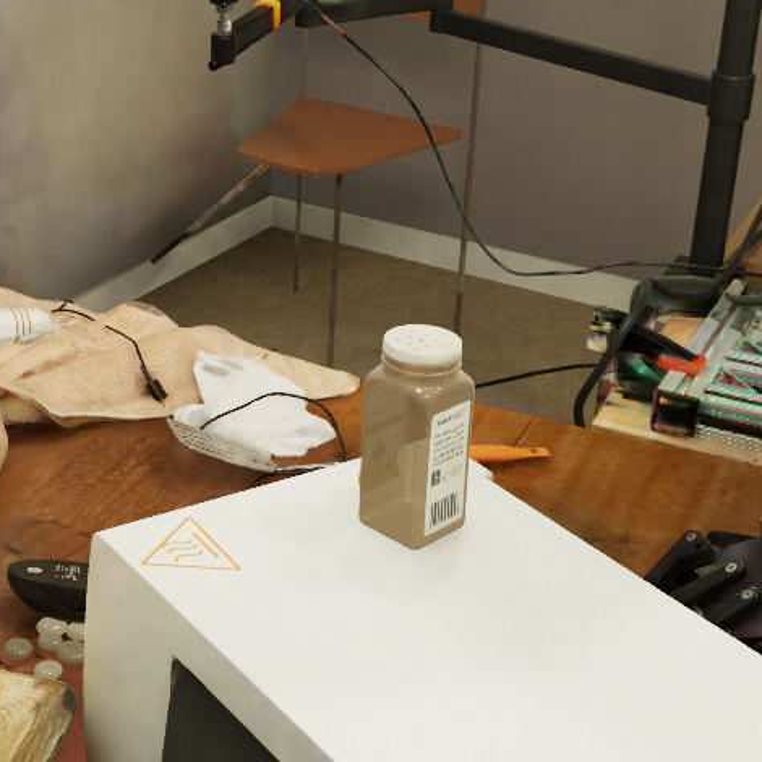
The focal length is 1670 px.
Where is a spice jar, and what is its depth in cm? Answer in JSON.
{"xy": [417, 419], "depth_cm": 81.0}
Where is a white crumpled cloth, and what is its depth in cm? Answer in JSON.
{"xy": [295, 433], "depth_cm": 138.0}
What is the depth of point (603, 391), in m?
1.520
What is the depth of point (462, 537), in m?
0.853
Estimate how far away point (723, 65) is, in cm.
164.0
